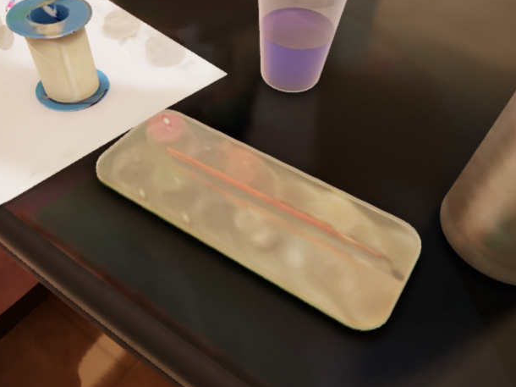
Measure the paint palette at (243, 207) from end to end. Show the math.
Real size ≈ 19.6 cm
Opposite edges: (115, 143), (403, 287)
Size in the image = √((403 - 115)² + (287 - 143)²) = 322 px
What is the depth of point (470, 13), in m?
0.408
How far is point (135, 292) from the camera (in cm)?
23.4
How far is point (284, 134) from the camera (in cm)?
30.8
